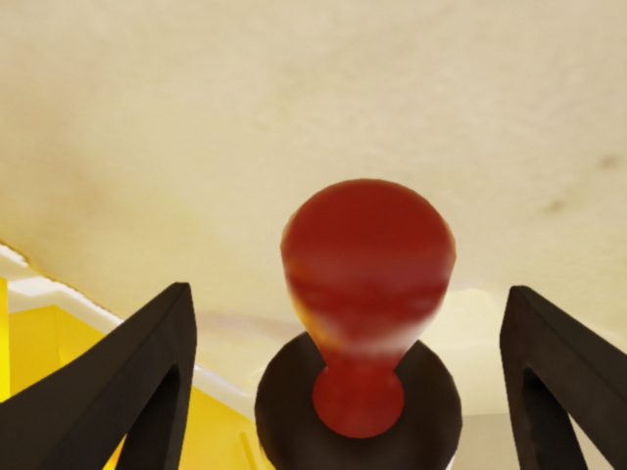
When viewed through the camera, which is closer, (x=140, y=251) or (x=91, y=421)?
(x=91, y=421)

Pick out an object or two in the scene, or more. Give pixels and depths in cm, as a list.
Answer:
- red stamp (338, 393): 12.3 cm

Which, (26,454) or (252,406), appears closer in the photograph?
(26,454)

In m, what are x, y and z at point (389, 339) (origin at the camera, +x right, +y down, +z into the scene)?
(0.011, 0.015, 0.095)

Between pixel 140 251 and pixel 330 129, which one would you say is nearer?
pixel 330 129

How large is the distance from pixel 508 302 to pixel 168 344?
60 millimetres

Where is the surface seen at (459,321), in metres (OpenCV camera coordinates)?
(0.034, 0.020, 0.147)

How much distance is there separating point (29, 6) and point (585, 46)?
0.235 ft

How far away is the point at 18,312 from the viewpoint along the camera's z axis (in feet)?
0.533

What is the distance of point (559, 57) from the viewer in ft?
0.270

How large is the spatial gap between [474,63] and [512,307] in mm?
48

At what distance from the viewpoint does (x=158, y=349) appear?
95 mm

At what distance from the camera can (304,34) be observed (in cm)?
8.3

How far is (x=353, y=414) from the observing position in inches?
4.91

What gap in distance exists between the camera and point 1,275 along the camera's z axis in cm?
14.9

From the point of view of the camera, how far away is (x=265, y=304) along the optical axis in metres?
0.149

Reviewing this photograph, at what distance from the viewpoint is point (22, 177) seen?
116mm

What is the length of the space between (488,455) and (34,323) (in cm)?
13.4
